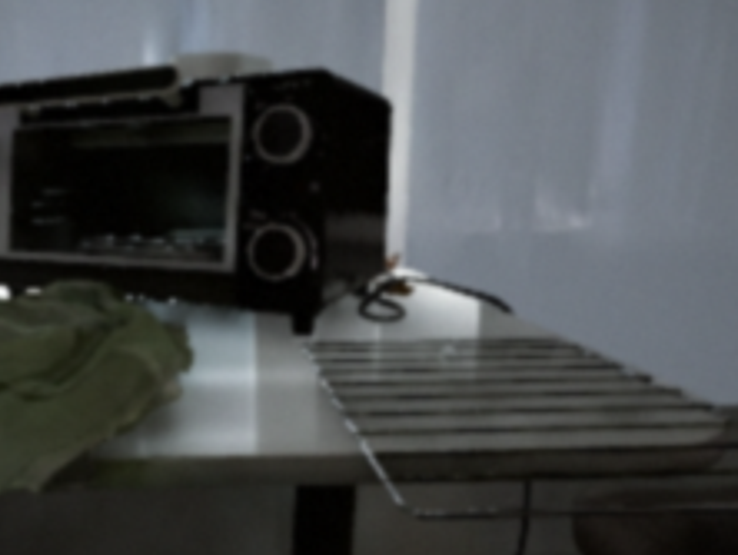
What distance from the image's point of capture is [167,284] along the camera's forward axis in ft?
1.680

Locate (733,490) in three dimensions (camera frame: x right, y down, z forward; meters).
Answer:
(0.494, 0.315, 1.076)

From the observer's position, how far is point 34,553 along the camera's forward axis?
111.6 centimetres

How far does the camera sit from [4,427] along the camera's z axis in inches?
9.58

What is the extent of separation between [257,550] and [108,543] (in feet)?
1.004

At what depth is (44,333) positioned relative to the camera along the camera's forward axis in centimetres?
33.9

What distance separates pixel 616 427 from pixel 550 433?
0.102 ft

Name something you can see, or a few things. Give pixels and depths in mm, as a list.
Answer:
- mini oven (177, 230): 510 mm

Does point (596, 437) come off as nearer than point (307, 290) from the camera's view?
Yes

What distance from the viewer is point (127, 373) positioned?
27.5 cm

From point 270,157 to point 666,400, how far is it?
11.52 inches

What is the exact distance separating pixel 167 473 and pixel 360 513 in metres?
1.111

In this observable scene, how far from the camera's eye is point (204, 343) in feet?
1.529

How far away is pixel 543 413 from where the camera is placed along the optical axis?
370 millimetres

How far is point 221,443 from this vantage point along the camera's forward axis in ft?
0.955

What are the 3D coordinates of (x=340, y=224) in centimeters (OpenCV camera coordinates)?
(-3.3, -4.2, 52.4)
